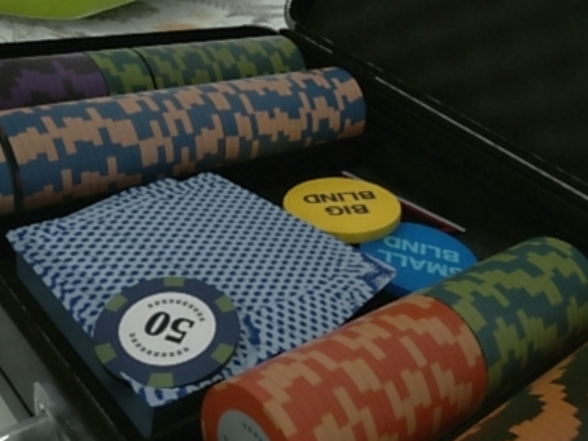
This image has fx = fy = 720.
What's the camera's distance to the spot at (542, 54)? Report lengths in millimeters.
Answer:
323
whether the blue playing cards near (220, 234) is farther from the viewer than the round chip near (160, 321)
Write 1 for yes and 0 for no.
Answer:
1
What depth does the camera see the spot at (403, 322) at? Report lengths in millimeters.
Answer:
192
